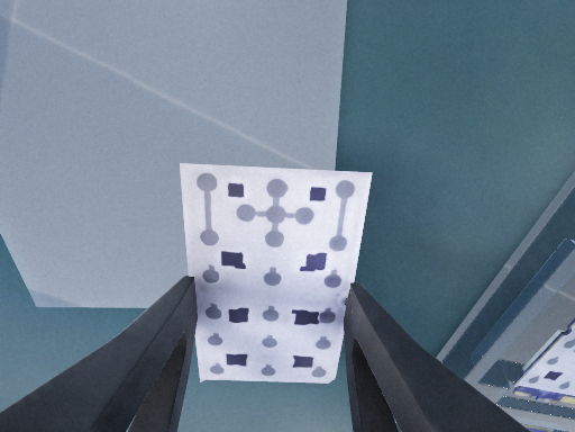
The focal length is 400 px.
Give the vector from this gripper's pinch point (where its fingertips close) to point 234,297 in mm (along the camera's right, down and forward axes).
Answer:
(-10, 0, -2)

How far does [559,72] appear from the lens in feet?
0.400

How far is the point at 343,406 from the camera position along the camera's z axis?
0.221m

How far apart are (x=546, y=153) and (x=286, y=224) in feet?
0.326

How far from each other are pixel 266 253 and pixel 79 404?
55 millimetres

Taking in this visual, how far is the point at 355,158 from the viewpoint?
0.138m

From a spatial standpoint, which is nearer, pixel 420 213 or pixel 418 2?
pixel 418 2

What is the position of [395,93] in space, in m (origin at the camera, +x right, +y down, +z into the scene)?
(0.034, -0.038, 0.126)

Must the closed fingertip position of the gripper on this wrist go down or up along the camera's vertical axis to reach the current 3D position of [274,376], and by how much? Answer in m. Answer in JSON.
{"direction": "down", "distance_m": 0.029}

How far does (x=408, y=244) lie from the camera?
159mm

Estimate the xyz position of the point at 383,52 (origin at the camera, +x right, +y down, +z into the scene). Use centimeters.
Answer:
(2.9, -4.9, 11.9)

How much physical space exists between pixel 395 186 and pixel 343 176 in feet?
0.191

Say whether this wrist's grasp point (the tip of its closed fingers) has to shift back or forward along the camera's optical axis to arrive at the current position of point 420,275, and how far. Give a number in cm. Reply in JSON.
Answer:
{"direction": "forward", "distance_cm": 5.6}

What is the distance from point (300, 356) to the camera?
124mm

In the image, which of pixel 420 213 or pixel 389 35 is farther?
pixel 420 213

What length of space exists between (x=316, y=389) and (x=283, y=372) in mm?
96

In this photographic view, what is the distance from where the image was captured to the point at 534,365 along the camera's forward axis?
180 mm

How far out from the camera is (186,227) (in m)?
0.098

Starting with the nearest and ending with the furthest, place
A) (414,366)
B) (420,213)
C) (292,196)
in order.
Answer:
1. (414,366)
2. (292,196)
3. (420,213)

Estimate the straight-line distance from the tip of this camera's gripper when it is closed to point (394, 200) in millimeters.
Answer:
63

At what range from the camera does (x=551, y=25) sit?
115 mm

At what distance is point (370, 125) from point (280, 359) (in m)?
0.080

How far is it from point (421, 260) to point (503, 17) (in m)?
0.090

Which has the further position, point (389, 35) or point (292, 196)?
point (389, 35)

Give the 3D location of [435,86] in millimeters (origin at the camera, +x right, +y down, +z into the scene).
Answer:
(46, -40, 124)

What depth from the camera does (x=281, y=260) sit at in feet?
0.339

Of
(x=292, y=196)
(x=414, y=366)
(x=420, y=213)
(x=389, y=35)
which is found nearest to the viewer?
(x=414, y=366)
